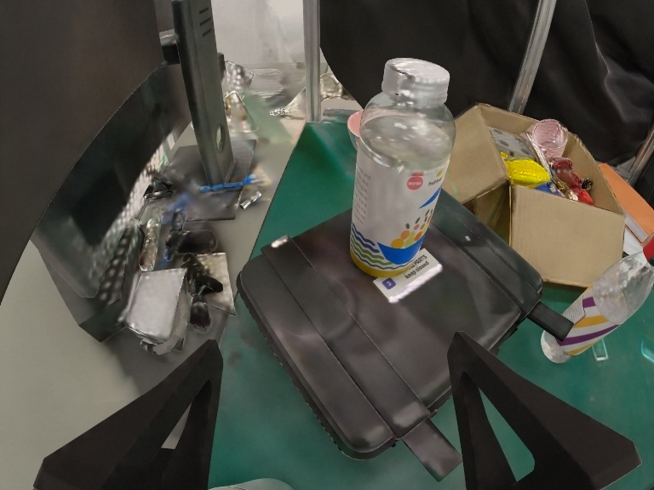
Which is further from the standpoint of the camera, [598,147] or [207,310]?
[598,147]

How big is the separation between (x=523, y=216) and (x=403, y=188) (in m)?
0.28

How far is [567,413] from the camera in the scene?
2.08 inches

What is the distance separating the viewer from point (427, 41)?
24.72 inches

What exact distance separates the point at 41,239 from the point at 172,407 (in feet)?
0.99

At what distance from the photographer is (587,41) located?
40.3 cm

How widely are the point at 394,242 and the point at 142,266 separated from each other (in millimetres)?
372

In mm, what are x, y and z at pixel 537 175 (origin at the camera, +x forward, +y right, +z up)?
(475, 384, 127)

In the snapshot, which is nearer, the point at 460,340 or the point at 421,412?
the point at 460,340

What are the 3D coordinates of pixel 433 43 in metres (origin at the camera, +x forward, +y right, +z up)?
(0.631, 0.260, 0.493)

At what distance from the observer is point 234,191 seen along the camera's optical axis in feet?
1.75

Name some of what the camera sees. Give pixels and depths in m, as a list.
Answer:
- white capped bottle (382, 242): 0.238 m
- black plastic case (347, 357): 0.232 m

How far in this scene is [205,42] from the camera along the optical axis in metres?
0.36

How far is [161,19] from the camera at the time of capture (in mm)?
372

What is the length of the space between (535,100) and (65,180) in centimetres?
93.8

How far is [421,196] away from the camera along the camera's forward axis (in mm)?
201

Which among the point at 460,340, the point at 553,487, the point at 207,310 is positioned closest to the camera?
the point at 553,487

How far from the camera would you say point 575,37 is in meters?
0.42
